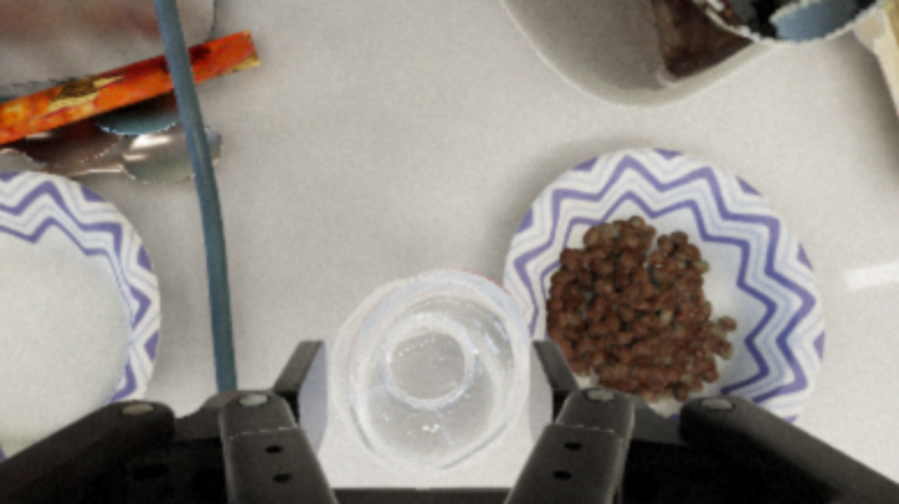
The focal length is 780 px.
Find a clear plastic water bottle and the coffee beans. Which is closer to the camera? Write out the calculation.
Clear plastic water bottle: at (433, 414), depth ≈ 20.7 cm
Coffee beans: at (605, 296), depth ≈ 38.3 cm
Depths: 20.7 < 38.3
Closer: clear plastic water bottle
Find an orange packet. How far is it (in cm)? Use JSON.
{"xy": [82, 101], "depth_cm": 38.4}
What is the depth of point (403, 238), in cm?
40.1
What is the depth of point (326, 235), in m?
0.401
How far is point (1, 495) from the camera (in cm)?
10.2
